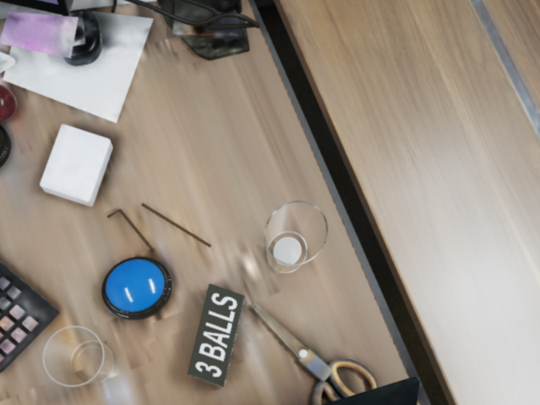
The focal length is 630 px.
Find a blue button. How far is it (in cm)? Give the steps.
Position in the image: (146, 286)
Edge pixels: (101, 288), (172, 288)
Apparent size = 172 − 101 = 71 px
Physical size ≈ 9.4 cm
Depth = focal length × physical size ÷ apparent size = 630 × 9.4 ÷ 71 = 83.4 cm
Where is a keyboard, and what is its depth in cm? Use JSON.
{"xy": [12, 306], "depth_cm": 83.1}
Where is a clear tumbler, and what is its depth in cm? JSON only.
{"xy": [74, 365], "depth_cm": 83.3}
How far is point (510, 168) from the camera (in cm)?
86.4
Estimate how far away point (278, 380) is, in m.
0.848
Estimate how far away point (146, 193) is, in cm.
88.4
